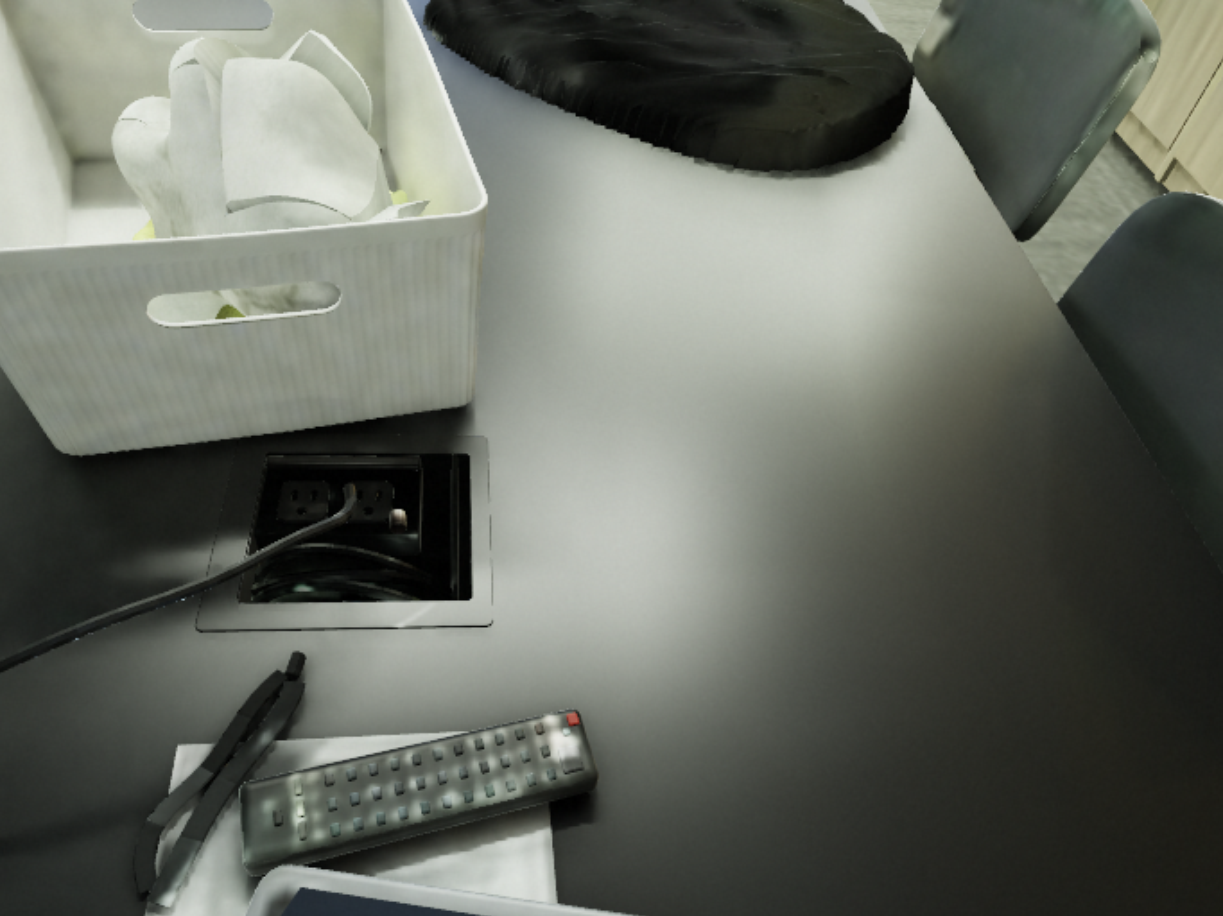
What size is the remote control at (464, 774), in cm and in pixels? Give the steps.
Physical size ≈ 17.3 cm
Endpoints: (240, 831), (589, 744)
Size in pixels = √((589 - 240)² + (831 - 744)²) = 360 px
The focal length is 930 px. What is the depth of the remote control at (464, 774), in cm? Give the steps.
Depth = focal length · physical size / size in pixels = 930 · 17.3 / 360 = 44.7 cm
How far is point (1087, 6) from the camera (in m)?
1.267
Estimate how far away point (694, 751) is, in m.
0.524
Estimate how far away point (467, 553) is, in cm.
62.2
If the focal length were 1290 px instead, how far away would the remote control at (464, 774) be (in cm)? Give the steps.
Depth = focal length · physical size / size in pixels = 1290 · 17.3 / 360 = 62.0 cm
